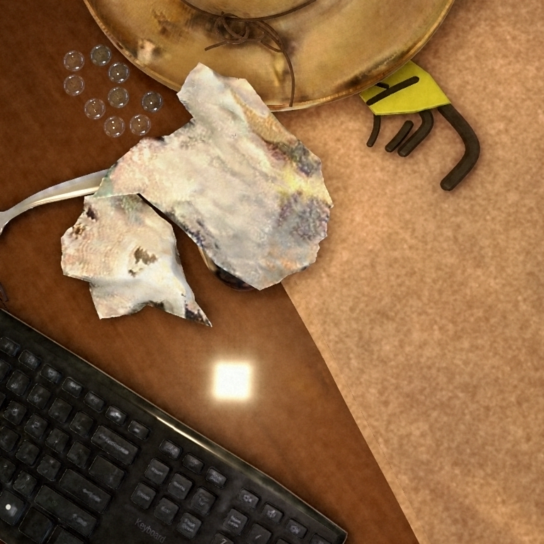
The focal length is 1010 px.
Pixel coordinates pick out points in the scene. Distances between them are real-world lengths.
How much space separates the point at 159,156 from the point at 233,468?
231mm

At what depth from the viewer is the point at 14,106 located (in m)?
0.794

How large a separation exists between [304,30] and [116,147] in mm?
172

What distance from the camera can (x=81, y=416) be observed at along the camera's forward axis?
0.711 meters

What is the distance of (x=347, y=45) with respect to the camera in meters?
0.718

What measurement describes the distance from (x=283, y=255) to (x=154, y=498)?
19.0 centimetres

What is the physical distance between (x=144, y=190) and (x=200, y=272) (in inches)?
2.84

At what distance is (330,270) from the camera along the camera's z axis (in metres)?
0.730

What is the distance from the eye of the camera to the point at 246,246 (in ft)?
2.334

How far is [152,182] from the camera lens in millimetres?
733

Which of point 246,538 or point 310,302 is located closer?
point 246,538

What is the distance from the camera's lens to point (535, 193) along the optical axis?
0.722 meters

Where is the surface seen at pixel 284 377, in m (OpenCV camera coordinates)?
(0.009, 0.076, 0.720)

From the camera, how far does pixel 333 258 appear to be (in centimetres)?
73.2

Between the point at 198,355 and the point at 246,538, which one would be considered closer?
the point at 246,538

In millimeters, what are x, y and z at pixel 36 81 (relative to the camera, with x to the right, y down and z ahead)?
(-186, -151, 796)
